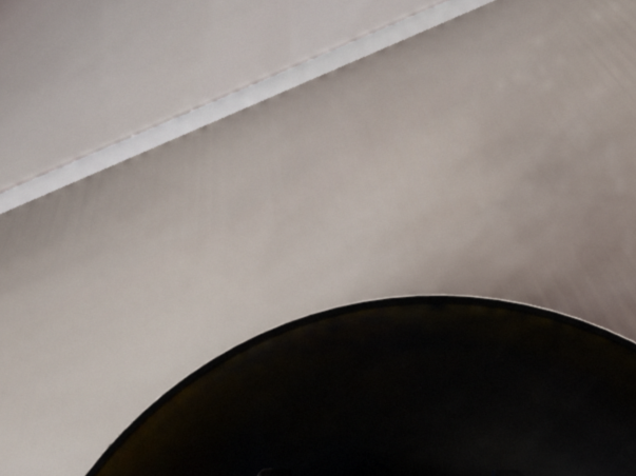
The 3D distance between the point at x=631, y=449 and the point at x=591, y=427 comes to 1.0 cm.
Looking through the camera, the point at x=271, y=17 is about 19.1 cm away.
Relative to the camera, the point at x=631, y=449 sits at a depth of 20.4 cm.
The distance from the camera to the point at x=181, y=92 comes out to 18.8 cm.
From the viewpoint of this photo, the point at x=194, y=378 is 18.0 cm away.
